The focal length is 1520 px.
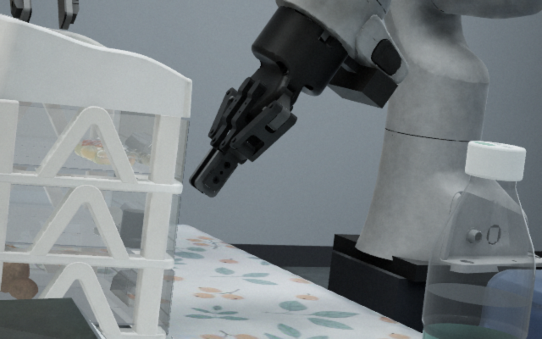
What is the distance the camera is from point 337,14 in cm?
130.4

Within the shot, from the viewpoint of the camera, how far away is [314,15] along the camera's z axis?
1.302 metres

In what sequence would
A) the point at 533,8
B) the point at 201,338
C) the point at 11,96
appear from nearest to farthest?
the point at 11,96 < the point at 201,338 < the point at 533,8

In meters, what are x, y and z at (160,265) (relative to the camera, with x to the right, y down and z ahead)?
(-0.089, 0.077, 1.218)

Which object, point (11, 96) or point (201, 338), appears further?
point (201, 338)

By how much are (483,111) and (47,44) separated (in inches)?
26.84

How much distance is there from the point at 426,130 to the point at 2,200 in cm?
63.8

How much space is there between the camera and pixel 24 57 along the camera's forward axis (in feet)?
3.791

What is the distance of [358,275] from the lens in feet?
5.650

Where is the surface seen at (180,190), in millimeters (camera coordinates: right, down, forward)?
(-72, 17, 1218)

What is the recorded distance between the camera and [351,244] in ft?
5.758

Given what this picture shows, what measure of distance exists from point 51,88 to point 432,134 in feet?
2.016

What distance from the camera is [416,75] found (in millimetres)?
1676

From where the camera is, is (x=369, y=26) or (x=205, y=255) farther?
(x=205, y=255)

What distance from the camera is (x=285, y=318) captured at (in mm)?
1372

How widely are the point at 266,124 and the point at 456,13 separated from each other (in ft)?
1.569

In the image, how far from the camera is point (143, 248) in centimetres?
121.7
